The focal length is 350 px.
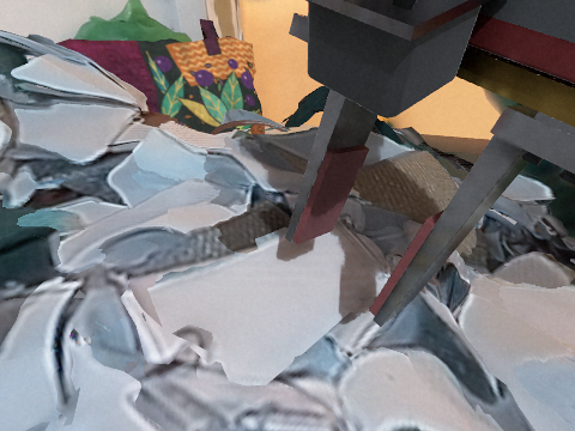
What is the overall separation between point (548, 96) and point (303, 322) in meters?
0.118

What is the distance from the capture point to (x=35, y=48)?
0.929 ft

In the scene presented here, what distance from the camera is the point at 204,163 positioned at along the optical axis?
23.5cm

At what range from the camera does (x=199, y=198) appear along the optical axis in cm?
21.2

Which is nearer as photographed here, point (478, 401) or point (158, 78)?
point (478, 401)

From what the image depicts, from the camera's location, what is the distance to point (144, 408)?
0.364 ft

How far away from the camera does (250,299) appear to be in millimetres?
156

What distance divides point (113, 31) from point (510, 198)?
0.753 metres

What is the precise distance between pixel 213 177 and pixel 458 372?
170 mm

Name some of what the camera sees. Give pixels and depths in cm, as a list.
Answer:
- light grey fabric scrap (258, 327): 14.4 cm

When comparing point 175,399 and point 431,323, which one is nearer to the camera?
point 175,399

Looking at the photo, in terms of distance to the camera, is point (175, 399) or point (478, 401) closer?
point (175, 399)

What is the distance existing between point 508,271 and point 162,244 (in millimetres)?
240

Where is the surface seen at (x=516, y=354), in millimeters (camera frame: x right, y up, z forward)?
(125, -76, 188)

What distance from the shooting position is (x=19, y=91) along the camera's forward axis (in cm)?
24.3

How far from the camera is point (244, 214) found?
0.214m

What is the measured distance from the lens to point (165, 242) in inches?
6.38

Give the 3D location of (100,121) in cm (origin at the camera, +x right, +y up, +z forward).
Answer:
(-14.4, 7.2, 27.1)
